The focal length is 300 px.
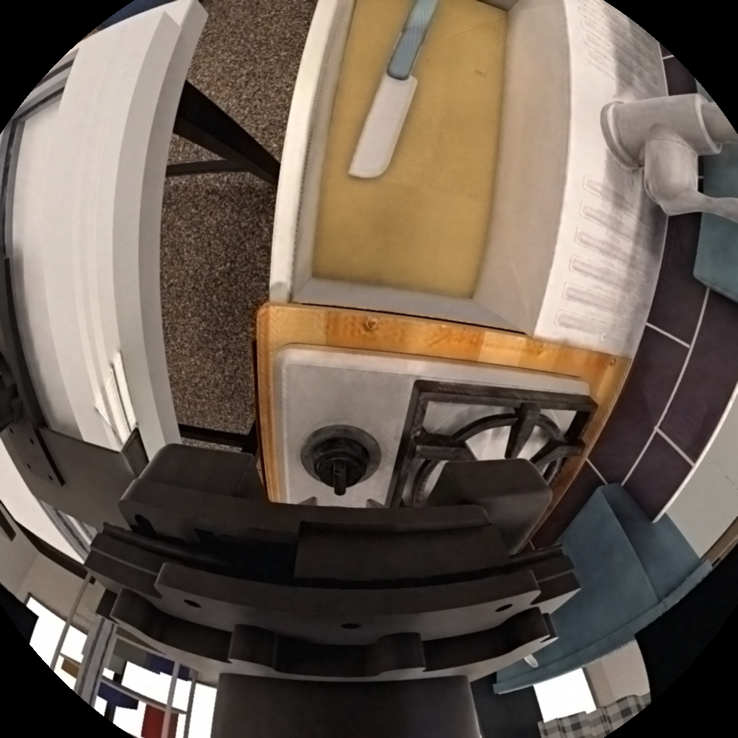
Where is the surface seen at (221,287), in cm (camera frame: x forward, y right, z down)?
(64.1, -35.0, -19.3)

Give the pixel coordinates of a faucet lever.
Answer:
(664, 199)

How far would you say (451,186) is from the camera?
0.693ft

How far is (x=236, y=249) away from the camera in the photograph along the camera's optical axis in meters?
0.605

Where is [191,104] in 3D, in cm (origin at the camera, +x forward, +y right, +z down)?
(15.2, -15.0, -22.4)

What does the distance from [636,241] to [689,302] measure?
0.059 metres

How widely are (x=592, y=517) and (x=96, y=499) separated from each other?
0.392m

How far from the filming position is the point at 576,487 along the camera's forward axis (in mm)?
223

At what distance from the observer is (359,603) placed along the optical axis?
0.026 m

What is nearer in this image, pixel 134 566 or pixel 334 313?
pixel 134 566

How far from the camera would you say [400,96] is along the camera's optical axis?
0.555 ft

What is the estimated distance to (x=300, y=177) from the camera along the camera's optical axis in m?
0.132

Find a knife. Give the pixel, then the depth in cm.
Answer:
[378,143], 19.0 cm

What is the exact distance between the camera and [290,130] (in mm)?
119

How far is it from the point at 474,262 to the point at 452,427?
0.488 feet

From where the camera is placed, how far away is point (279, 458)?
0.589 feet

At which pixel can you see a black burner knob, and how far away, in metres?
(344, 467), 0.156 metres

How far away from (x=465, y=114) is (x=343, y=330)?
221 mm

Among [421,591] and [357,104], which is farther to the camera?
[357,104]

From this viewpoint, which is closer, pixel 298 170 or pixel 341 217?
pixel 298 170
